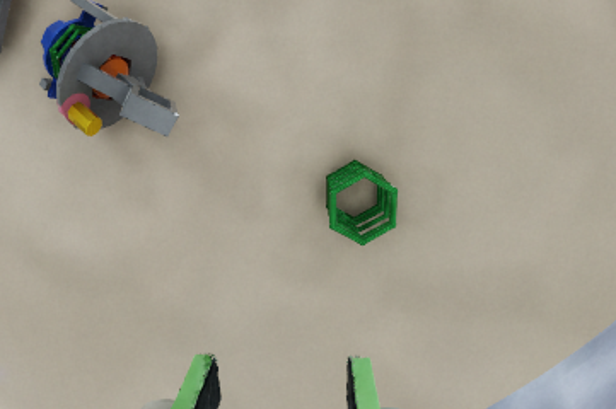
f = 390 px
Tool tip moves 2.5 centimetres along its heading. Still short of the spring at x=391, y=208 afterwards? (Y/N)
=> Y.
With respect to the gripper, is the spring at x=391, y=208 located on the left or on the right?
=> right
